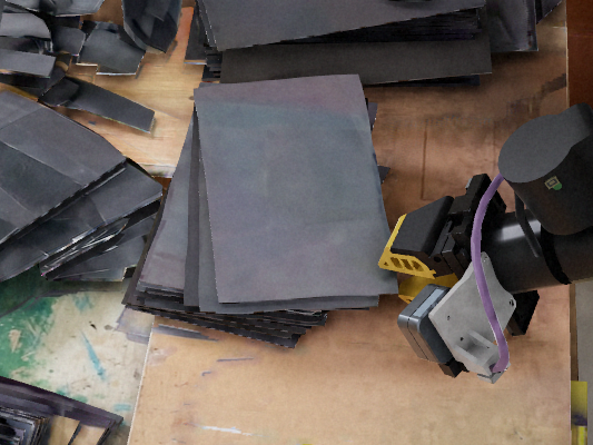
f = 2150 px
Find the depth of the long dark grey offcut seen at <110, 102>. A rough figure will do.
Measured from the camera, the long dark grey offcut seen at <110, 102> is 6 feet away.

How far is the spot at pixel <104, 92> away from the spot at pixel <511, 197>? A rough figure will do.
Straight-line distance, the spot at pixel <104, 92> to the spot at pixel <511, 197>: 1 foot.

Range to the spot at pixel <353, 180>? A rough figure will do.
The camera sees the spot at pixel <353, 180> at a depth of 5 feet.

